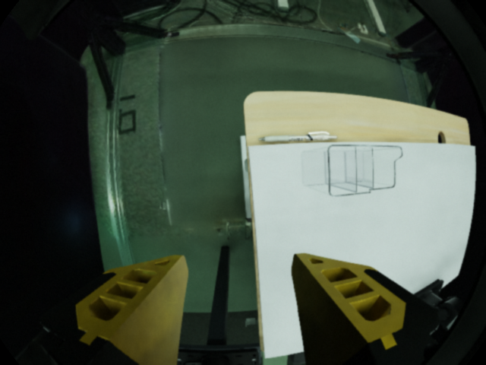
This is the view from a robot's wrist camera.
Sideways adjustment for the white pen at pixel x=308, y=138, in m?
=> Right by 0.118 m.
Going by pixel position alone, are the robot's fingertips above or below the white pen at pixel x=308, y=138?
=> Below.
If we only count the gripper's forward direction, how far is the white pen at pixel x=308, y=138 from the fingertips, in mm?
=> 255 mm.
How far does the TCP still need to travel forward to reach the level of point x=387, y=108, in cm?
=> 29.5 cm.
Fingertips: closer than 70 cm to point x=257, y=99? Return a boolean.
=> True
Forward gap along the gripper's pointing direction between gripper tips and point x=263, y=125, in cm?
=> 26.9 cm.
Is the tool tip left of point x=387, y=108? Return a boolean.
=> True
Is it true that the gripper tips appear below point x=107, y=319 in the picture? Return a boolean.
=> False.
